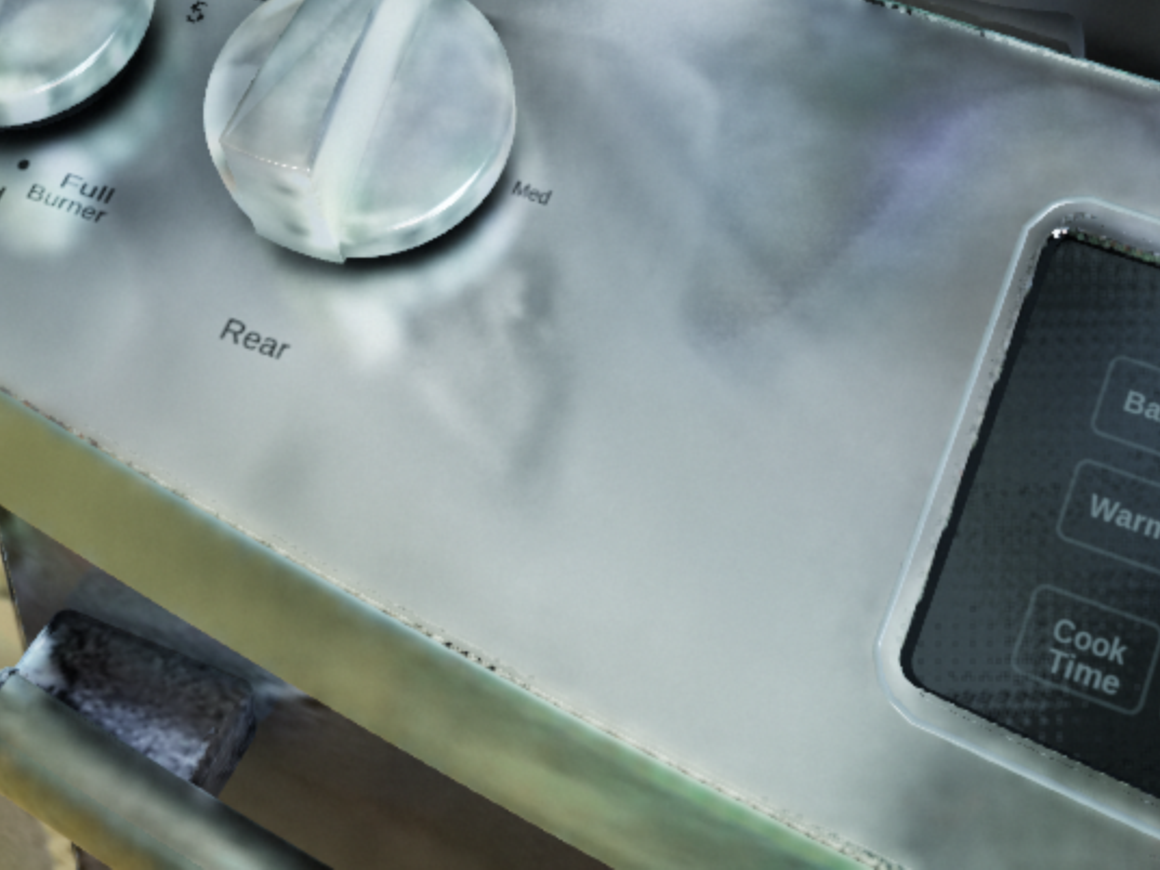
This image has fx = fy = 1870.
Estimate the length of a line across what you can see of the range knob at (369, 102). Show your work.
True size ≈ 5.3 cm
Opposite edges: (231, 193), (489, 24)
Size in pixels = √((489 - 231)² + (193 - 24)²) = 308 px
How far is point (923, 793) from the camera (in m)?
0.273
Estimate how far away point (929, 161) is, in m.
0.314
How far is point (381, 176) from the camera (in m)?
0.300
